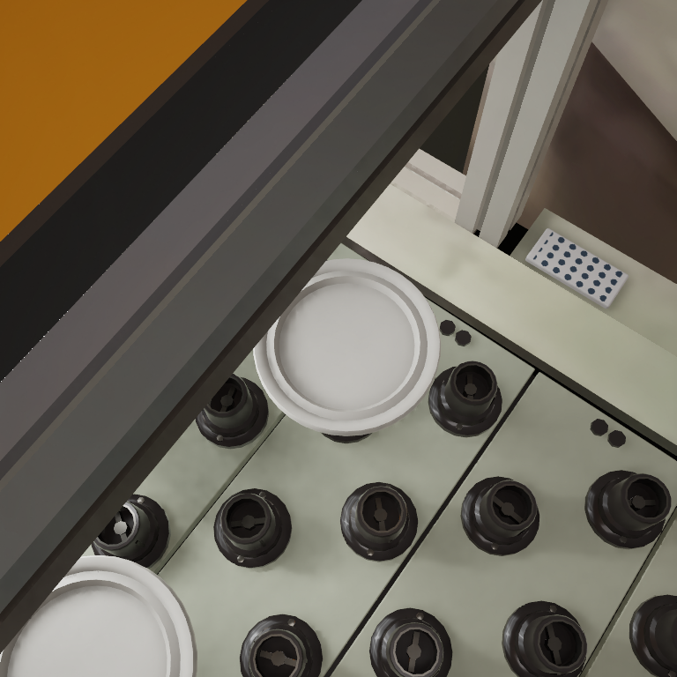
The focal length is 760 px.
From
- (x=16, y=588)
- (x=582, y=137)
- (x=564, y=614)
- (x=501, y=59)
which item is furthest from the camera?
(x=582, y=137)

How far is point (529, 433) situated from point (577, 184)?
63.6 centimetres

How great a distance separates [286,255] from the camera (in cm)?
27.3

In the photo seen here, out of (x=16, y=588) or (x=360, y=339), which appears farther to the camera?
(x=360, y=339)

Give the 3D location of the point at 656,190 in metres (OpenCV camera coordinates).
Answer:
(0.408, -0.190, 0.979)

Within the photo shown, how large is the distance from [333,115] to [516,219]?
40.6 centimetres

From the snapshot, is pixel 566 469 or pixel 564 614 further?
pixel 566 469

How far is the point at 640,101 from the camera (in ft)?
3.053

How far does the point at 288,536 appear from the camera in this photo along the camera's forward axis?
0.581 meters

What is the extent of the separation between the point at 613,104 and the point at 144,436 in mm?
899

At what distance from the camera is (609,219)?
3.620 feet

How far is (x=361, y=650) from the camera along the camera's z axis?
557 millimetres

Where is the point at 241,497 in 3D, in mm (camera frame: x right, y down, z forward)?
(-70, 115, 550)

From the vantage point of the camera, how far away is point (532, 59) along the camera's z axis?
1.603 feet

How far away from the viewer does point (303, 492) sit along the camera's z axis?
1.972 ft

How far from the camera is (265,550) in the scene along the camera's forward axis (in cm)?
56.7

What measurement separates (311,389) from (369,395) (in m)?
0.037
